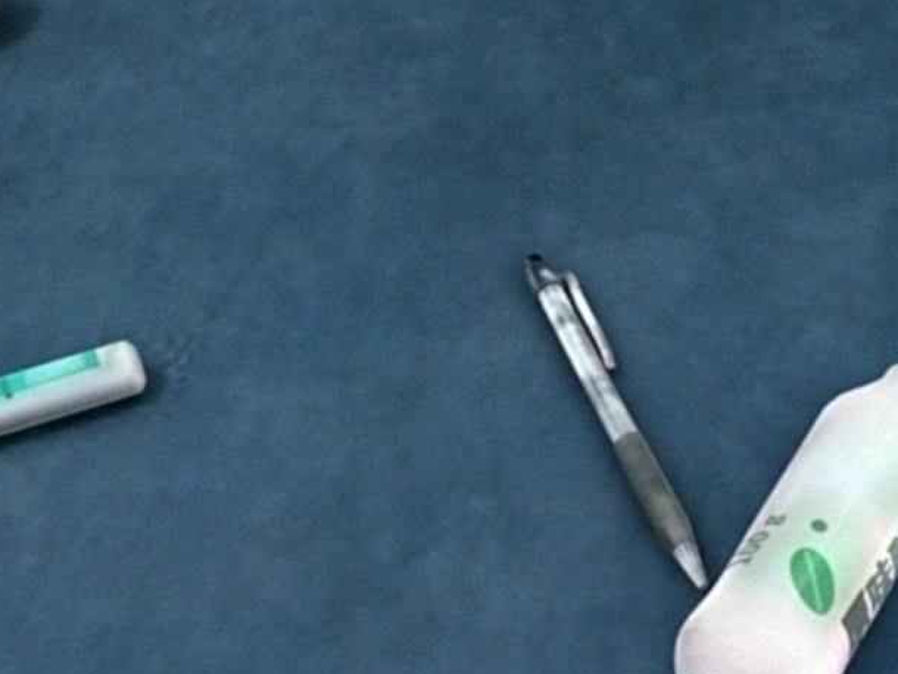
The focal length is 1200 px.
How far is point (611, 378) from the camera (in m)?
0.396
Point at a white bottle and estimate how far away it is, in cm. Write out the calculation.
Position in the image: (884, 449)
Edges: (754, 521), (887, 592)
Apparent size = sqrt((887 - 754)**2 + (592 - 521)**2) = 151 px
Physical size ~ 3.8 cm
Distance from the camera = focal length * physical size / apparent size = 1200 * 3.8 / 151 = 30.2 cm
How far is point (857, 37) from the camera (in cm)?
51.9
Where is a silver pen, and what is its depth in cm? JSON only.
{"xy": [654, 487], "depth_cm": 35.4}
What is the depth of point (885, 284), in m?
0.417
